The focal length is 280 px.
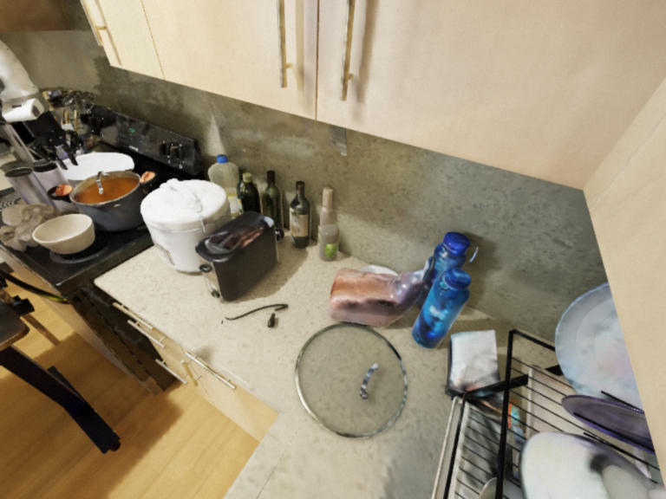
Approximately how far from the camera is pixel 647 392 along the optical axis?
171 millimetres

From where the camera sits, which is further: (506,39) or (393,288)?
(393,288)

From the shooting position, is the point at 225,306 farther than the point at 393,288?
Yes

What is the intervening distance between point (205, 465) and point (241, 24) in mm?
1644

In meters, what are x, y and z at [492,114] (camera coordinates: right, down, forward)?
(0.229, -0.193, 0.396)

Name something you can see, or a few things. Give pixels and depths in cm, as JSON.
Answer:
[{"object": "dark green bottle", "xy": [297, 223], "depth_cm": 104.5}, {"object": "cookware", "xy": [93, 189], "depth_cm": 98.2}, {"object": "oven door", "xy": [126, 361], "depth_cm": 118.1}, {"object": "glass lid", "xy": [364, 383], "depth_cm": 71.0}, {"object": "black toaster", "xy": [234, 243], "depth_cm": 83.8}]

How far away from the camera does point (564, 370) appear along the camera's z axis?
46.5 cm

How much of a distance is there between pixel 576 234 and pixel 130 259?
4.567 ft

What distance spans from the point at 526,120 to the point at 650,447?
50.7 cm

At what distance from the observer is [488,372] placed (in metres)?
0.68

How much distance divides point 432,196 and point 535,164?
0.42m

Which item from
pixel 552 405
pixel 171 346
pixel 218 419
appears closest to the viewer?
pixel 552 405

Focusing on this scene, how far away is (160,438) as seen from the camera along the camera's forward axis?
4.359 feet

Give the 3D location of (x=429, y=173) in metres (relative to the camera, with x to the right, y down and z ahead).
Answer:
(0.274, -0.215, 0.786)

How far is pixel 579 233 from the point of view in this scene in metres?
0.69

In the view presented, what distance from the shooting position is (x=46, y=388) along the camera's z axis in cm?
115.0

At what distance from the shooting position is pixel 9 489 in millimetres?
1160

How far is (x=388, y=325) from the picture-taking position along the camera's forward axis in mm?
865
